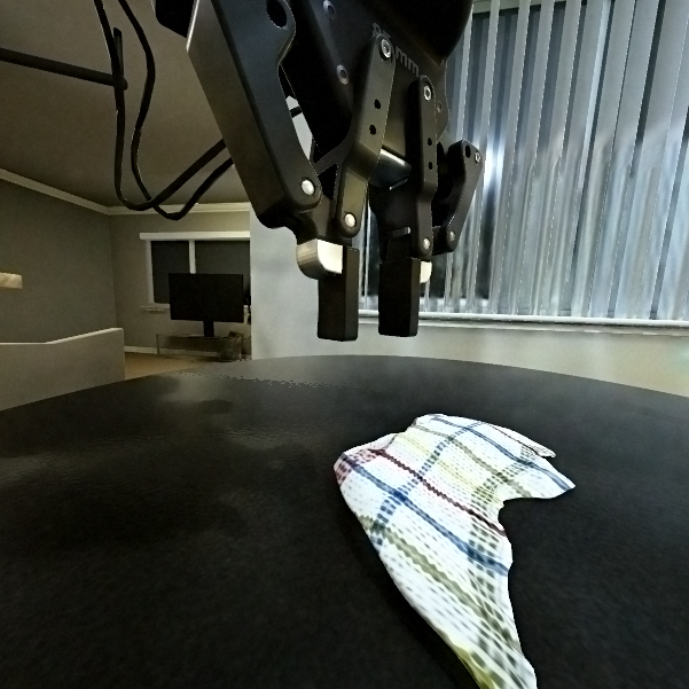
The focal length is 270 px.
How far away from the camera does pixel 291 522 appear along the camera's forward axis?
0.17m

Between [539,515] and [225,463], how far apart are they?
240 millimetres

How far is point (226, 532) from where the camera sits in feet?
0.53

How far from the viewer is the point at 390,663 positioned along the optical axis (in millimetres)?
102

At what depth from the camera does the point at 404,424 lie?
0.32 meters

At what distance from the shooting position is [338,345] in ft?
3.71

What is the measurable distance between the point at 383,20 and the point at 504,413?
1.311ft

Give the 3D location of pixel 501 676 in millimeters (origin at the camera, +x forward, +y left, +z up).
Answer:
(92, -56, -118)

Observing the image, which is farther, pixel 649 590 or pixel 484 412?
pixel 484 412

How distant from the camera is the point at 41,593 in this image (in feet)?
0.42

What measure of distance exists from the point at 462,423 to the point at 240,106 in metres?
0.28

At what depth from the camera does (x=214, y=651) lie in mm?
105

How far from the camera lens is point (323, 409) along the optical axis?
1.176 ft

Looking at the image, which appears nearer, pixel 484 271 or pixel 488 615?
pixel 488 615

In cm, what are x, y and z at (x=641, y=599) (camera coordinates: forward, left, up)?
(12.5, -14.5, -12.4)

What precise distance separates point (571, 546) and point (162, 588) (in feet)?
0.73
